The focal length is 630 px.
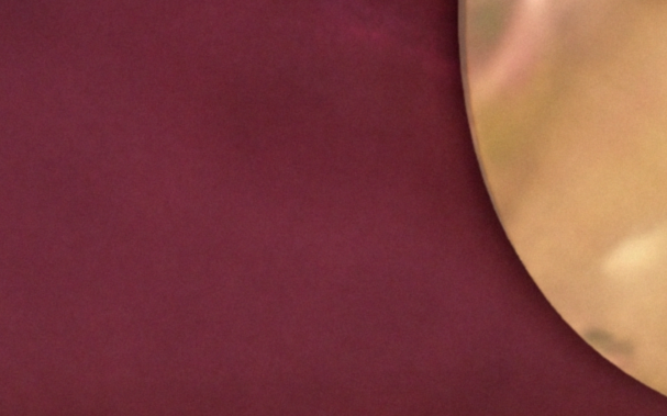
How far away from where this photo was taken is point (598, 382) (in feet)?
0.454

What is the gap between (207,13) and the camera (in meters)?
0.100

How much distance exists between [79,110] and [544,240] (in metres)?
0.085

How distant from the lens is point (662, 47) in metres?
0.102

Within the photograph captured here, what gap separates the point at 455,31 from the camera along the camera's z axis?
10.4 cm

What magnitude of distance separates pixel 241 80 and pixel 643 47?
6.3cm

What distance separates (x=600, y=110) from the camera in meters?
0.106

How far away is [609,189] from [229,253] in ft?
0.226

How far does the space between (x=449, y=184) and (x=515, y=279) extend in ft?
0.084

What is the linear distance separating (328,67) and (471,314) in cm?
5.8

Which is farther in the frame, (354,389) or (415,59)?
(354,389)

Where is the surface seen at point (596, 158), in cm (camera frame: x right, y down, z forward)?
(4.4, -0.8, 10.9)

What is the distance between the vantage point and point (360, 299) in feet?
0.412

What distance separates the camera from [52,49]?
0.101m

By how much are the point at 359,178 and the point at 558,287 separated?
43 millimetres

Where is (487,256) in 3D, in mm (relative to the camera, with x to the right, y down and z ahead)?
(30, 10, 123)

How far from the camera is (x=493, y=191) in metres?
0.111

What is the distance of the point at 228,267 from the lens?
0.396ft

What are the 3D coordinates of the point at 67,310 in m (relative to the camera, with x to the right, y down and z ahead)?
(-0.054, 0.021, 0.123)
